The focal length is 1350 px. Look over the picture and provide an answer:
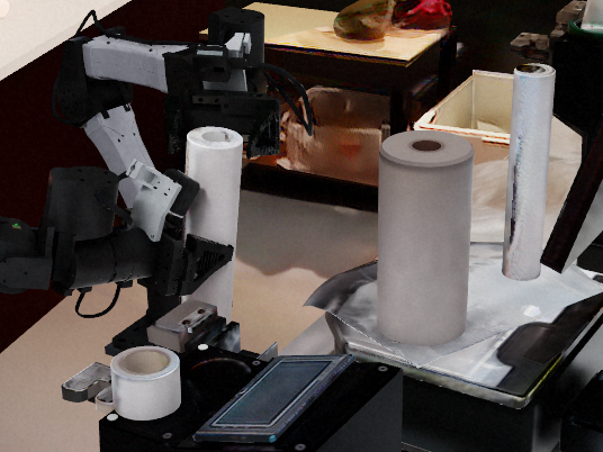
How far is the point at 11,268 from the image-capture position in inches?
53.99

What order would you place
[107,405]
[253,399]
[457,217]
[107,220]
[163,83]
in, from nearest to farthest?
[253,399], [107,405], [107,220], [457,217], [163,83]

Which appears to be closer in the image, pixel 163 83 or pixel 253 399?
pixel 253 399

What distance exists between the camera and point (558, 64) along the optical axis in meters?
2.099

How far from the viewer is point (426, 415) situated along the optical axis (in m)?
1.718

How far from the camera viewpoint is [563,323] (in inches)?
69.53

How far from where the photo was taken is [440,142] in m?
1.666

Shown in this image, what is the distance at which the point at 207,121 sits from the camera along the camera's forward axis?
1.617m

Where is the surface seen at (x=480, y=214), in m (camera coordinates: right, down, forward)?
(0.303, -0.020, 2.290)

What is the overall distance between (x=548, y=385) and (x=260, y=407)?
652 millimetres

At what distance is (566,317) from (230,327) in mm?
624

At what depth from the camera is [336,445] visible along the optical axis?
3.529 ft

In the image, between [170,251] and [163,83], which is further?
[163,83]

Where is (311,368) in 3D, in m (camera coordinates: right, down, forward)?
(0.008, 0.123, 1.166)

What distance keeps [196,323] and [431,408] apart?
52.0 centimetres

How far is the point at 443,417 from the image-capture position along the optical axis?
1705mm

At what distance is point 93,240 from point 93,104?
507 mm
